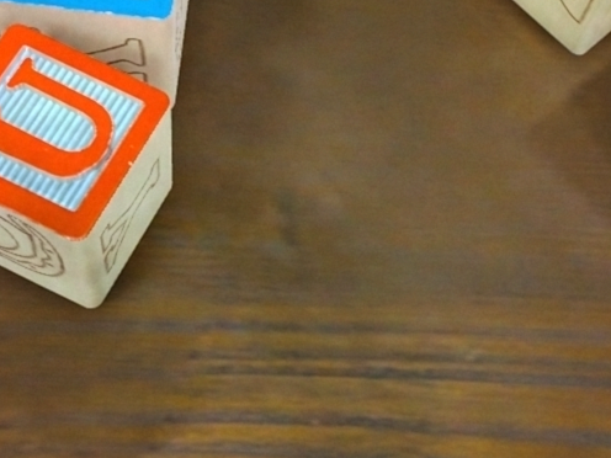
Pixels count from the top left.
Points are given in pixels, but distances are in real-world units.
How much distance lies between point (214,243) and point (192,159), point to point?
1.8 centimeters.

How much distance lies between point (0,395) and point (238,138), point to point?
6.5 centimeters.

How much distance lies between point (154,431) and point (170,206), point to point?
4.2 centimeters.

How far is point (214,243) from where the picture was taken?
19.3 centimeters.

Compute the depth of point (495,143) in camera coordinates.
20.8 centimeters.

